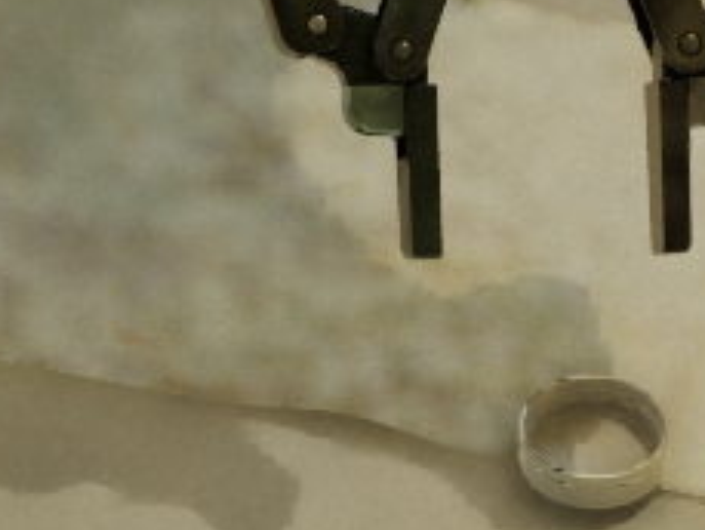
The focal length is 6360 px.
Query: Depth to the small white screw cap seen at x=608, y=445, please.
(1) 142 cm
(2) 413 cm
(3) 242 cm
Result: (1)
Query: Please give distance of the small white screw cap seen at x=608, y=445 from the point at x=226, y=109.
(1) 25 cm
(2) 8 cm
(3) 44 cm
(4) 14 cm
Result: (4)
Query: How far is the point at x=300, y=479 away from the point at x=500, y=408?
(1) 10 cm
(2) 5 cm
Result: (2)
